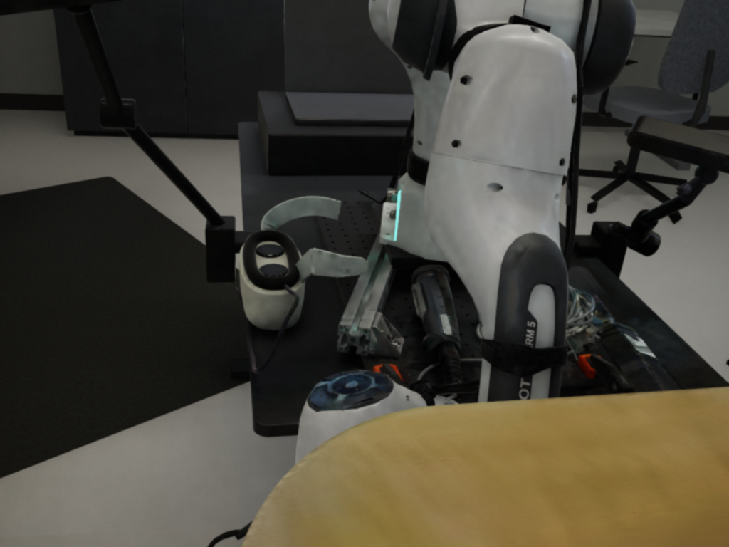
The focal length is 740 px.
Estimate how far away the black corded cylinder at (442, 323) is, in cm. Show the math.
True size: about 4.2 cm
Endpoints: (424, 327), (456, 321)
Size in pixels = sqrt((456 - 424)^2 + (327 - 321)^2) = 33 px
Depth = focal length * true size / size in pixels = 740 * 4.2 / 33 = 94.2 cm
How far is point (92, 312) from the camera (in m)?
2.330
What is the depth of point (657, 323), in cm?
106.8
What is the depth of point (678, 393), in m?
0.423
